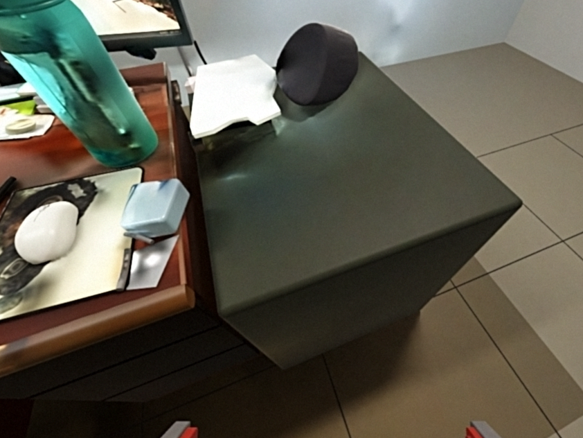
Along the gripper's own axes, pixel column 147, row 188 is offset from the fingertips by 26.8 cm left, 14.6 cm up and 28.4 cm forward.
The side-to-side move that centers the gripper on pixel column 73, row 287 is 32.9 cm left.
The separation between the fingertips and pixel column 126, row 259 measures 37.9 cm.
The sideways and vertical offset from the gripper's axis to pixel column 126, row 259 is 27.3 cm left and 4.3 cm up.
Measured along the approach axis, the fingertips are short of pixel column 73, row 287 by 24.8 cm.
